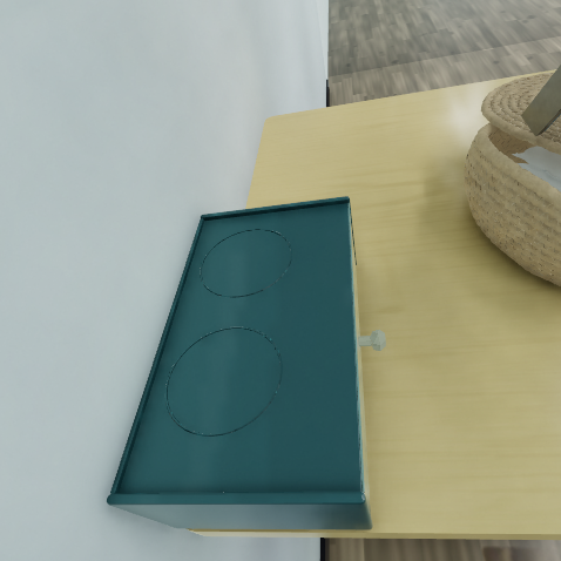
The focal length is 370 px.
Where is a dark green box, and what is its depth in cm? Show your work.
Pixel: (279, 308)
Edge pixels: (238, 529), (261, 206)
Size in the image = √((261 - 238)² + (529 - 206)²) = 324 px
True size ≈ 25.1 cm
Distance from the camera = focal length · true size / size in the image = 370 · 25.1 / 324 = 28.7 cm
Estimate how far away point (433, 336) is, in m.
0.324
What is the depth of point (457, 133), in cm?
50.9
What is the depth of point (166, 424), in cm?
22.5
